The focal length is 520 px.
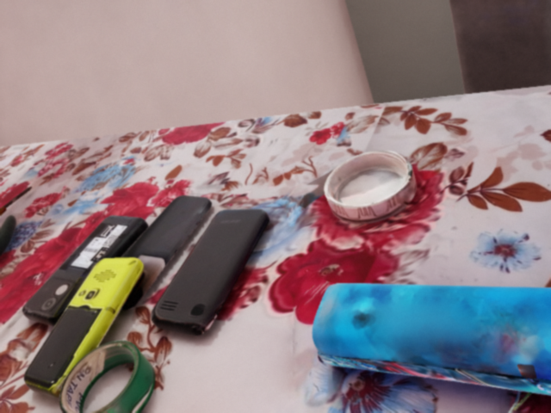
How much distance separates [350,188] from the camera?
1.229ft

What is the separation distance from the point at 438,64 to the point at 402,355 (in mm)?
1710

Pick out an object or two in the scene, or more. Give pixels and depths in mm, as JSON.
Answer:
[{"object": "green tape roll", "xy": [143, 389], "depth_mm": 290}, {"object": "blue flashlight housing", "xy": [418, 315], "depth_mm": 229}, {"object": "yellow phone", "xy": [72, 331], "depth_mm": 339}, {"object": "black phone back cover", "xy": [215, 265], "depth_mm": 349}]

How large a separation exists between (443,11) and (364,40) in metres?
0.284

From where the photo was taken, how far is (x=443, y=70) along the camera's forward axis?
177.9cm

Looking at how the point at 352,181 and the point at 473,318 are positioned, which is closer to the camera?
the point at 473,318

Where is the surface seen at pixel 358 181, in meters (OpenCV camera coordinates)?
(0.060, -0.018, 0.377)

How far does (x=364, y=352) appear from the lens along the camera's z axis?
242 millimetres

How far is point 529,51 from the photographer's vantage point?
21.96 inches

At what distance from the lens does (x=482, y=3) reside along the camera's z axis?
54.4 centimetres

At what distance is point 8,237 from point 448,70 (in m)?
1.602

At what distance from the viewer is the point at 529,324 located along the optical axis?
202mm

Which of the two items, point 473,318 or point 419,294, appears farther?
point 419,294

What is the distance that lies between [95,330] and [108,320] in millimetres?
11

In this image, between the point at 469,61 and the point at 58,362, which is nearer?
the point at 58,362

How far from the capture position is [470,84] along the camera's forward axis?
611 mm

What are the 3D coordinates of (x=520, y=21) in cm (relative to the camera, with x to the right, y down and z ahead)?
(25.6, -19.3, 54.1)

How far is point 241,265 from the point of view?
1.132 ft
